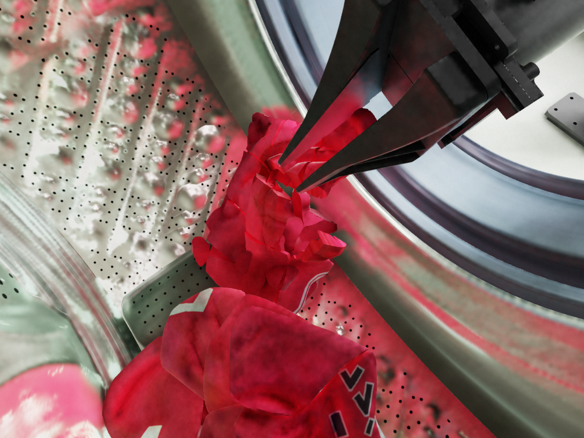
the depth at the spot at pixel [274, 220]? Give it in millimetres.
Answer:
270
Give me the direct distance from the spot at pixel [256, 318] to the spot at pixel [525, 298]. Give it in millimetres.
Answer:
154
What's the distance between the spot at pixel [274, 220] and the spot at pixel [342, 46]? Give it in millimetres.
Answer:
143
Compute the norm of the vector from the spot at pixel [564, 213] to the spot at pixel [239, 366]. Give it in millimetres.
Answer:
216
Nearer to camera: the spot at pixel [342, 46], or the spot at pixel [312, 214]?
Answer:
spot at pixel [342, 46]
